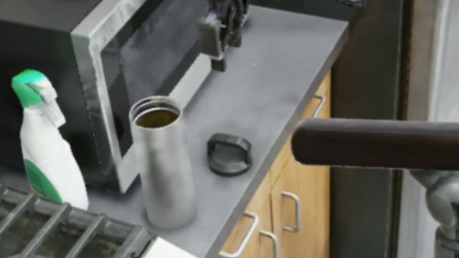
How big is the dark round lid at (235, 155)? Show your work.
Real span ≈ 7.5 cm
Edges: (207, 155), (253, 155)
Span in the image = 253 - 207 = 46 px
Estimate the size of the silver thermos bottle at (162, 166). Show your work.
Real span ≈ 20.6 cm
Edges: (153, 96), (172, 230)
Span in the image = √((172 - 153)² + (230 - 96)²) = 135 px
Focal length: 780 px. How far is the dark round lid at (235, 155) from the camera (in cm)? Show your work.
Depth = focal length · real span / span in the image = 780 · 7.5 / 46 = 127.2 cm
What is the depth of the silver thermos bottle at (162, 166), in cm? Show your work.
Depth = focal length · real span / span in the image = 780 · 20.6 / 135 = 119.0 cm
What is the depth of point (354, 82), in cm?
165.9
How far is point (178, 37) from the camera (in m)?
1.286
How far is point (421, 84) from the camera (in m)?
1.584
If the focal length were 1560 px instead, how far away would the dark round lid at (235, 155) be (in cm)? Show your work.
Depth = focal length · real span / span in the image = 1560 · 7.5 / 46 = 254.3 cm
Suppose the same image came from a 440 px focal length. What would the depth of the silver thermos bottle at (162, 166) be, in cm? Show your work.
Depth = focal length · real span / span in the image = 440 · 20.6 / 135 = 67.1 cm
